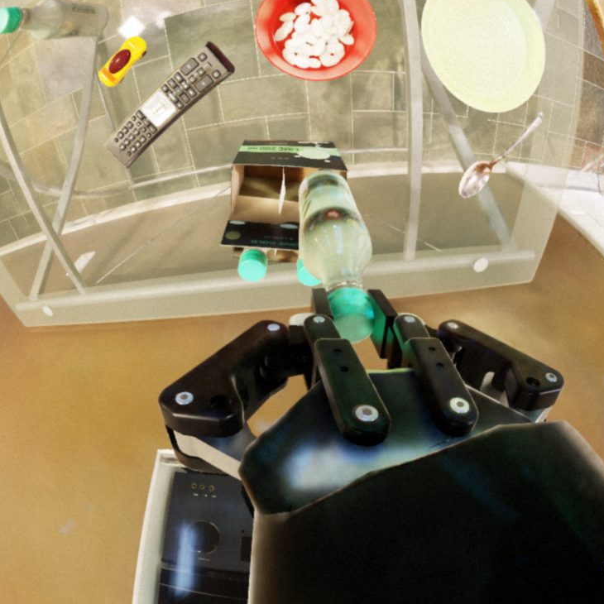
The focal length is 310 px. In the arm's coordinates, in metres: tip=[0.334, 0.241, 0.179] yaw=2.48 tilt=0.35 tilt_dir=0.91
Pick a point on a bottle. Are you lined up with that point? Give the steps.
Bottle: pixel (328, 254)
Where the gripper would land: (323, 194)
Offset right in the picture: about -0.008 m
Offset up in the picture: about 0.014 m, after correcting for the viewing angle (in raw pixels, the point is below the landing spot)
Picture right, in the arm's axes = (cos(yaw), sin(yaw)) = (cos(2.48), sin(2.48)) = (-0.789, 0.614)
Picture up, in the arm's axes = (-sin(yaw), cos(yaw)) = (-0.614, -0.789)
Move = offset right * picture right + offset up * picture up = -0.008 * (-0.789, 0.614) + 0.014 * (-0.614, -0.789) = (-0.002, -0.016) m
New position = tip + move = (0.334, 0.241) + (-0.002, -0.016) = (0.332, 0.225) m
Distance to move = sqrt((-0.002)^2 + (-0.016)^2) = 0.016 m
Lined up (within 0.02 m)? 0.016 < 0.02, so yes
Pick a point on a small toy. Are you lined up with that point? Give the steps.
Small toy: pixel (131, 47)
Where the gripper would land: (323, 194)
Offset right in the picture: about -0.217 m
Offset up in the picture: about 0.160 m
Picture right, in the arm's axes = (cos(yaw), sin(yaw)) = (cos(2.48), sin(2.48)) = (-0.789, 0.614)
Picture up, in the arm's axes = (-sin(yaw), cos(yaw)) = (-0.614, -0.789)
Move = offset right * picture right + offset up * picture up = -0.217 * (-0.789, 0.614) + 0.160 * (-0.614, -0.789) = (0.073, -0.259) m
New position = tip + move = (0.334, 0.241) + (0.073, -0.259) = (0.407, -0.018) m
Distance to move = sqrt(0.073^2 + (-0.259)^2) = 0.269 m
Lined up (within 0.02 m)? 0.269 >= 0.02, so no
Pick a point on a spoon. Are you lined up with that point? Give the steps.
Spoon: pixel (469, 184)
Where the gripper would land: (323, 194)
Offset right in the picture: about 0.225 m
Offset up in the picture: about -0.014 m, after correcting for the viewing angle (in raw pixels, the point is above the landing spot)
Picture right, in the arm's axes = (cos(yaw), sin(yaw)) = (cos(2.48), sin(2.48)) = (-0.789, 0.614)
Picture up, in the arm's axes = (-sin(yaw), cos(yaw)) = (-0.614, -0.789)
Move = offset right * picture right + offset up * picture up = 0.225 * (-0.789, 0.614) + (-0.014) * (-0.614, -0.789) = (-0.169, 0.149) m
New position = tip + move = (0.334, 0.241) + (-0.169, 0.149) = (0.165, 0.390) m
Distance to move = sqrt((-0.169)^2 + 0.149^2) = 0.225 m
Lined up (within 0.02 m)? 0.225 >= 0.02, so no
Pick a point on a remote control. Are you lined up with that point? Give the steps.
Remote control: pixel (192, 90)
Where the gripper would land: (323, 194)
Offset right in the picture: about -0.142 m
Offset up in the picture: about 0.093 m
Picture right, in the arm's axes = (cos(yaw), sin(yaw)) = (cos(2.48), sin(2.48)) = (-0.789, 0.614)
Picture up, in the arm's axes = (-sin(yaw), cos(yaw)) = (-0.614, -0.789)
Move = offset right * picture right + offset up * picture up = -0.142 * (-0.789, 0.614) + 0.093 * (-0.614, -0.789) = (0.055, -0.161) m
New position = tip + move = (0.334, 0.241) + (0.055, -0.161) = (0.389, 0.080) m
Distance to move = sqrt(0.055^2 + (-0.161)^2) = 0.170 m
Lined up (within 0.02 m)? 0.170 >= 0.02, so no
